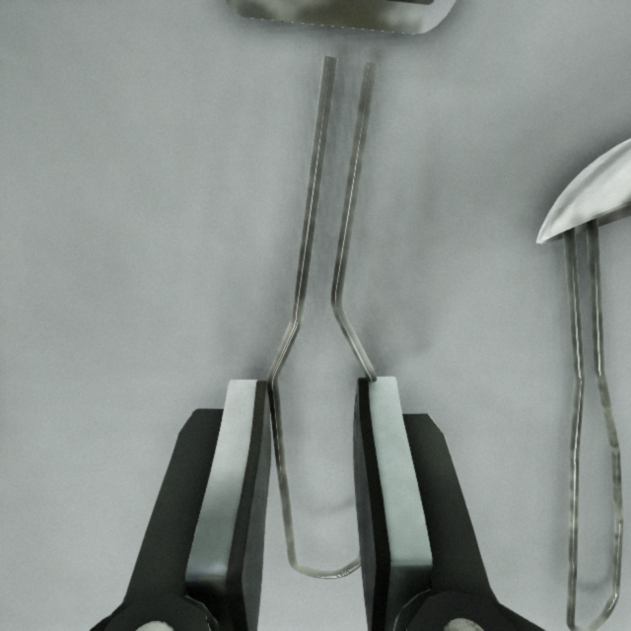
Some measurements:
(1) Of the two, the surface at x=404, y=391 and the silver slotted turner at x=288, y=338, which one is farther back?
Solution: The surface at x=404, y=391
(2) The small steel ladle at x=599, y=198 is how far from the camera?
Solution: Approx. 6.2 centimeters
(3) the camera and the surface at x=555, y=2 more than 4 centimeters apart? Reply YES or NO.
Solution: YES
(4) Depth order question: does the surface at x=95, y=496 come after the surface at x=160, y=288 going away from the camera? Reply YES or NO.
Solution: YES
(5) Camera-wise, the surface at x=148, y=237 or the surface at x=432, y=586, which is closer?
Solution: The surface at x=432, y=586
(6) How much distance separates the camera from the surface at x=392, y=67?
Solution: Approx. 7.6 centimeters
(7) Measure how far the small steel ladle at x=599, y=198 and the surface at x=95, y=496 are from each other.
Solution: Approx. 11.8 centimeters
